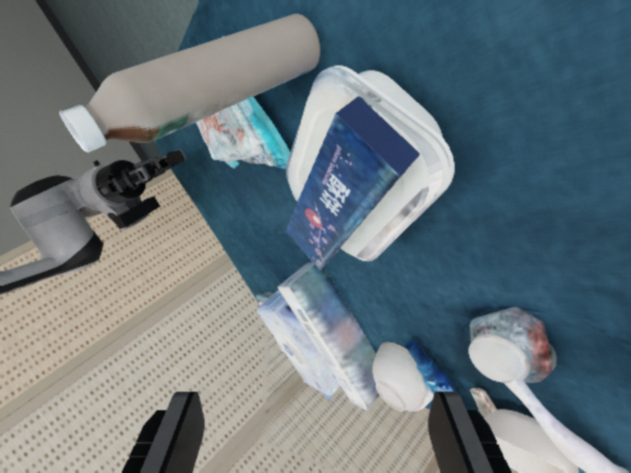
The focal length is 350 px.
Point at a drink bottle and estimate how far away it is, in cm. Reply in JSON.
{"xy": [233, 59], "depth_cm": 28.5}
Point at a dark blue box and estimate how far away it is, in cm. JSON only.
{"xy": [353, 147], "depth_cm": 22.9}
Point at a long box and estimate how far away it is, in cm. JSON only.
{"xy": [329, 322], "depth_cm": 58.8}
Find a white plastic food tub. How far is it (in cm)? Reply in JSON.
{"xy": [382, 81], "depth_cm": 28.8}
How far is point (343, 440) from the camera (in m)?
1.116
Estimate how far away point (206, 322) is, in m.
1.197
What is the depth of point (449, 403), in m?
0.110
